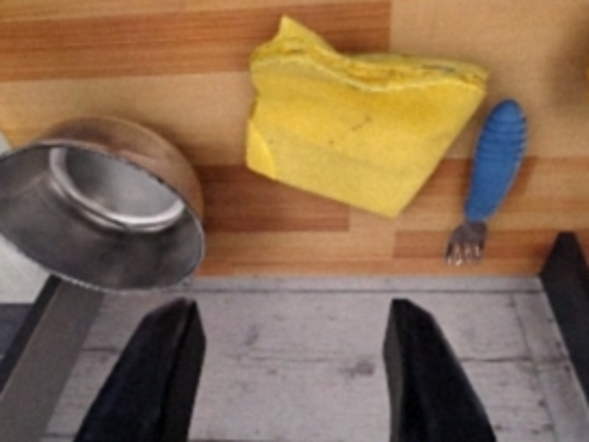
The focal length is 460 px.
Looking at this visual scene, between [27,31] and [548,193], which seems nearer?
[27,31]

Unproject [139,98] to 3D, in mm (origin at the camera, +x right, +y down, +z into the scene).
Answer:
(-84, -68, 246)

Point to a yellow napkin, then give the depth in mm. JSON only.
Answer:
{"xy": [312, 98], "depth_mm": 220}

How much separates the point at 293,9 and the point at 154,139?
0.100 m

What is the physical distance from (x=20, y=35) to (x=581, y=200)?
32.4 cm

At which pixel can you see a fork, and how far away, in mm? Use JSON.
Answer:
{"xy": [509, 124], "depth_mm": 227}

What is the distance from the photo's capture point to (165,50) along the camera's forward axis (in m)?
0.224

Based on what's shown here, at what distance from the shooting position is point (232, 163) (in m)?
0.274

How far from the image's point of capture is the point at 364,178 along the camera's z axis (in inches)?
10.40

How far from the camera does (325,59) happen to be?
0.612 feet

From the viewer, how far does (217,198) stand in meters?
0.296

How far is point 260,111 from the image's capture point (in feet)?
0.774

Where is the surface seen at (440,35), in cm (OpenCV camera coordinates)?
(6.8, -8.8, 20.9)

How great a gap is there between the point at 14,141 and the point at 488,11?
269mm

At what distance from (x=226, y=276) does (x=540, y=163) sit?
0.752 feet

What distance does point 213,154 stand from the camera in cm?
27.0

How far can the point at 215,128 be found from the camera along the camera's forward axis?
257mm

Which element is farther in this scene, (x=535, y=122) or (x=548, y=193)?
(x=548, y=193)

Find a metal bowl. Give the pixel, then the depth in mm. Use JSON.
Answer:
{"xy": [72, 222], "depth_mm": 304}
